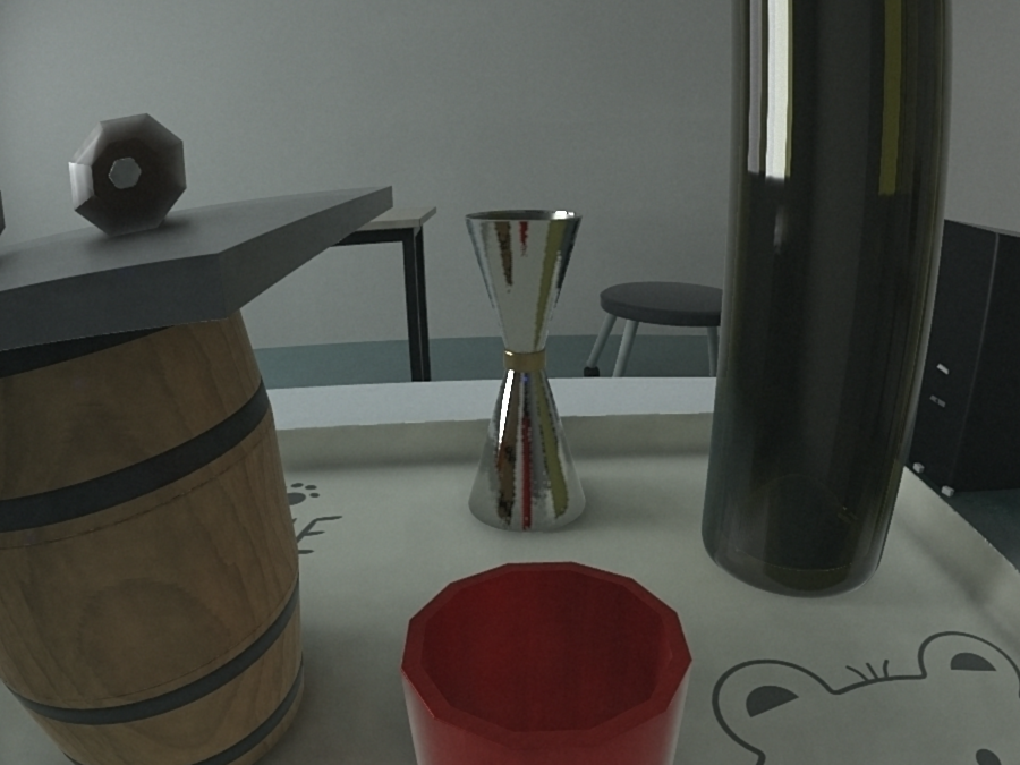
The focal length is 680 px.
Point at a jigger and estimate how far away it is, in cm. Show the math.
Pixel: (521, 425)
Edge pixels: (522, 209), (526, 532)
Apparent size = sqrt((526 - 522)^2 + (532 - 209)^2) = 323 px
Physical size ≈ 12.3 cm
Depth = focal length * physical size / apparent size = 680 * 12.3 / 323 = 25.9 cm
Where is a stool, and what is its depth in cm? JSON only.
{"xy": [704, 307], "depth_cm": 186.9}
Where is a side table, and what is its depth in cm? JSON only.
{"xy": [392, 231], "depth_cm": 168.8}
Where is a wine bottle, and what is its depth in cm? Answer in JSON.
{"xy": [839, 255], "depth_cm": 16.6}
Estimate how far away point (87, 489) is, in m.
0.103
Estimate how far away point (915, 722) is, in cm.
16.4
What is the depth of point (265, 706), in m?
0.153
